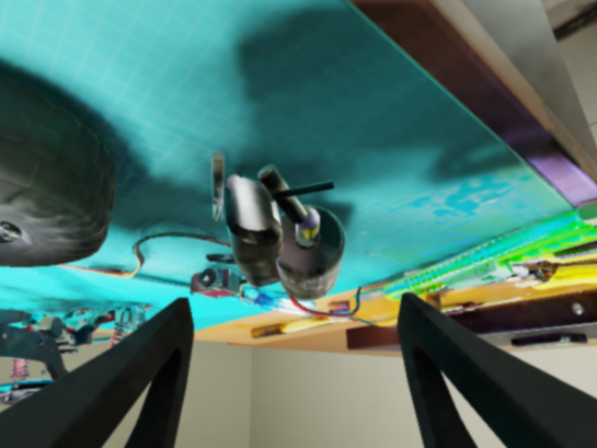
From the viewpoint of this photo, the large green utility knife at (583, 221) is 0.160 m away.
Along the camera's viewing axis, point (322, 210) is 0.148 m out.
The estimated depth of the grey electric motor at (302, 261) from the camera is 0.140 m.
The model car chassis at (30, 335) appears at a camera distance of 0.218 m.
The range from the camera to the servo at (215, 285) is 0.220 m.
